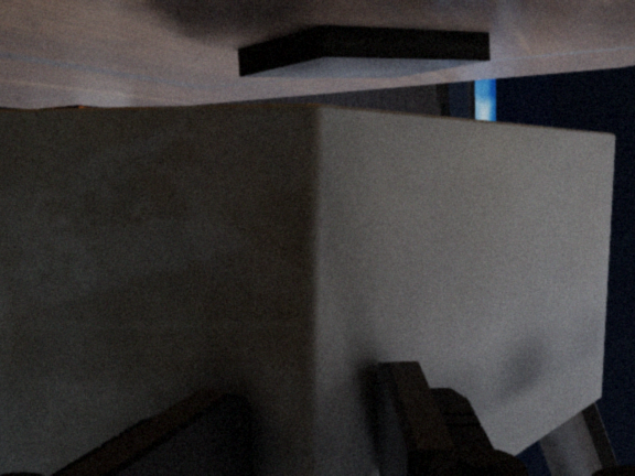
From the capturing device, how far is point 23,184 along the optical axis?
0.576ft

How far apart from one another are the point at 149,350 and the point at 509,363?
0.295 ft

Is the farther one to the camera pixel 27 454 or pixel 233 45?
pixel 233 45

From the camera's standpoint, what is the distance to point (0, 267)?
7.14 inches

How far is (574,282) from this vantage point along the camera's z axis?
0.243 metres

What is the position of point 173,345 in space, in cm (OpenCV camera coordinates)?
(-2.5, 1.9, 15.5)

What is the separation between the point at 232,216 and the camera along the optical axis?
0.479ft

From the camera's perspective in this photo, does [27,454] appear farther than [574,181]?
No

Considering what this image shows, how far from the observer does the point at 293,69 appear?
0.675 metres

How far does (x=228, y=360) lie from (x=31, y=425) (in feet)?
0.182

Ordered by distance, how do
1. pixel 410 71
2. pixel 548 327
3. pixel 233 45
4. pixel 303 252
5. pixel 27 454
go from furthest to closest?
pixel 410 71 → pixel 233 45 → pixel 548 327 → pixel 27 454 → pixel 303 252

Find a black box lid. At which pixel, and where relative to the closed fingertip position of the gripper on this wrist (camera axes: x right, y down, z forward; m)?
(326,46), offset (0.008, -0.163, 0.457)

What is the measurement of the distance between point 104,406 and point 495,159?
0.314ft

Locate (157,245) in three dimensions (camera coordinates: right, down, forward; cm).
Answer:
(-2.8, 0.1, 15.6)

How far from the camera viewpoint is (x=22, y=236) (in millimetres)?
177

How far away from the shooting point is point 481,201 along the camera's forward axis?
189 mm

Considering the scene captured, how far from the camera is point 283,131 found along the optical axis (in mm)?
139
